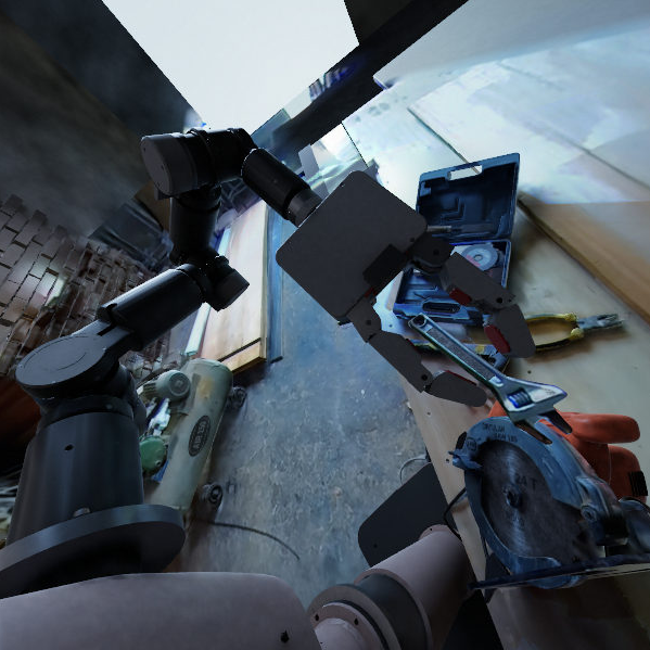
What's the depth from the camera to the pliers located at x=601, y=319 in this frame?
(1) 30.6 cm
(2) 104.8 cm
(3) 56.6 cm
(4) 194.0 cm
3
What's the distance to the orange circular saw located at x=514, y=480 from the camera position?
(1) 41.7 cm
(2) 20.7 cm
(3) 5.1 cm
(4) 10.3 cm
1
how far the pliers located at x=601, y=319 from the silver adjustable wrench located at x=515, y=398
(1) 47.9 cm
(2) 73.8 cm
1
